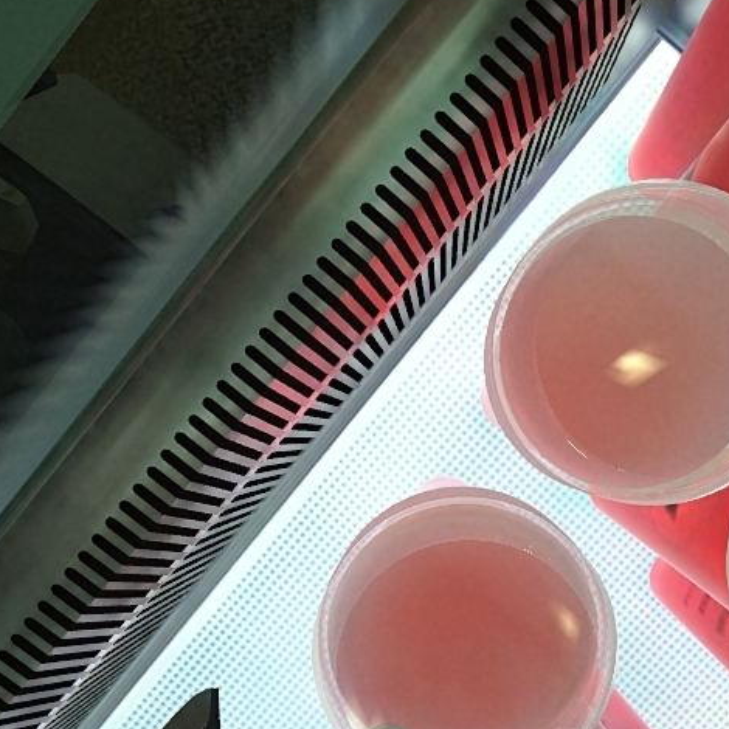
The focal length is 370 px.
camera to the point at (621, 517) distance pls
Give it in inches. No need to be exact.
7 inches
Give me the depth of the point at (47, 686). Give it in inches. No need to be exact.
8 inches
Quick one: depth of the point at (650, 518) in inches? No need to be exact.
6 inches
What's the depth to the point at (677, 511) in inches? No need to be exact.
5 inches
